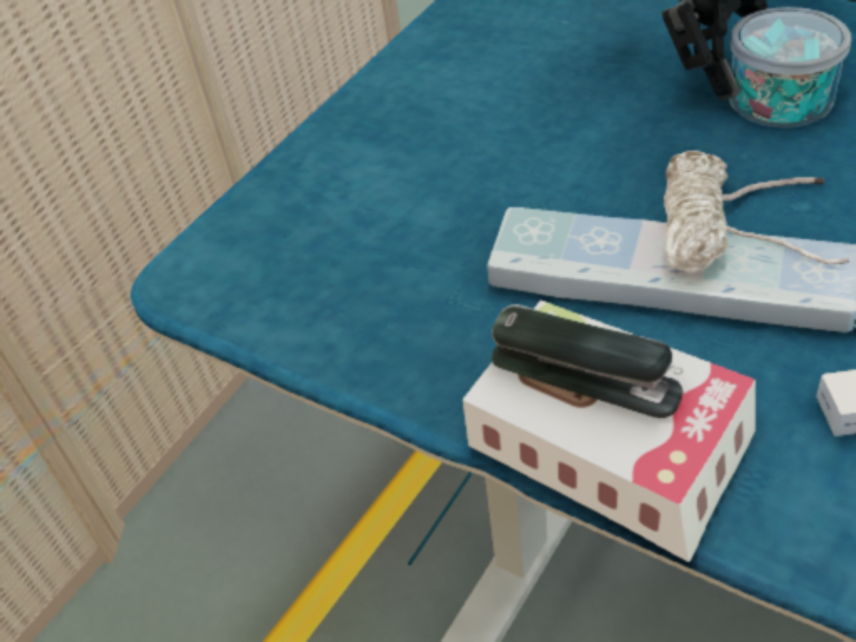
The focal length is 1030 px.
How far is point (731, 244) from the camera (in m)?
0.820
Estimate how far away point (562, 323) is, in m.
0.677
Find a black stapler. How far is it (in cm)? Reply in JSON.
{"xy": [555, 346], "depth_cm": 66.6}
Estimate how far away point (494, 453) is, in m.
0.720
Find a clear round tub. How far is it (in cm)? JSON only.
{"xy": [756, 89], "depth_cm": 94.0}
